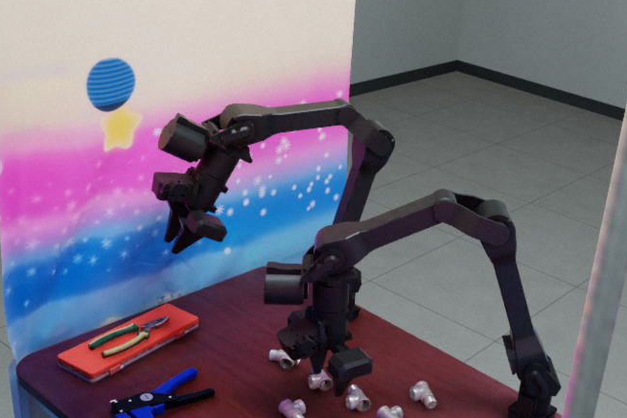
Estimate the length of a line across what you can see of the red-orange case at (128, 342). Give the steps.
True size ≈ 24.9 cm
Endpoints: (69, 371), (190, 314)
Apparent size = √((190 − 69)² + (371 − 314)²) = 134 px
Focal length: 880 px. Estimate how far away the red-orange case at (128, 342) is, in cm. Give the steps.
Depth = focal length × true size / apparent size = 880 × 24.9 / 134 = 163.5 cm
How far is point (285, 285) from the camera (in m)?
1.353
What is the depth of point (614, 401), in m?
2.907
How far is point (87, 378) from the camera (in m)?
1.491
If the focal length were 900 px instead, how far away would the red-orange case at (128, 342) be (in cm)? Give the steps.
Depth = focal length × true size / apparent size = 900 × 24.9 / 134 = 167.2 cm
